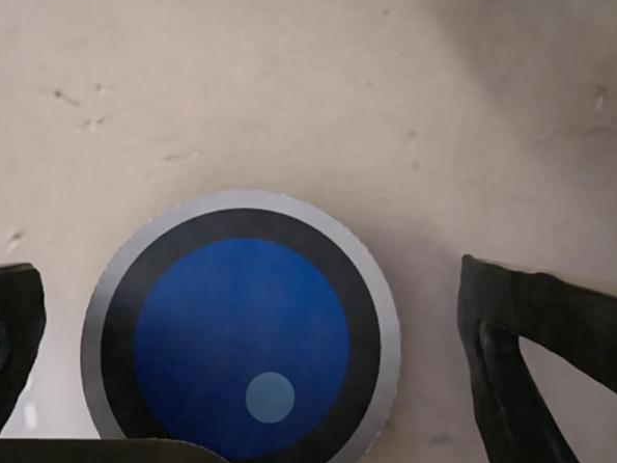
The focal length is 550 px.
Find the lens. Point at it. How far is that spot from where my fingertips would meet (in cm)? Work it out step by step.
Where the fingertips would meet: at (252, 295), depth ≈ 10.4 cm
Lens: at (207, 312), depth ≈ 9.4 cm
Forward = object depth - fingertip depth = 9.4 - 10.4 = -1.0 cm
Right of the fingertips ≈ -0.6 cm
Down from the fingertips ≈ 0.2 cm
Straight-line distance = √(forward² + right² + down²) = √((-1.0)² + (-0.6)² + 0.2²) = 1.2 cm
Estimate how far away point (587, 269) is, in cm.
14.1
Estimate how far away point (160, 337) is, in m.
0.093
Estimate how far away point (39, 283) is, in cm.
10.3
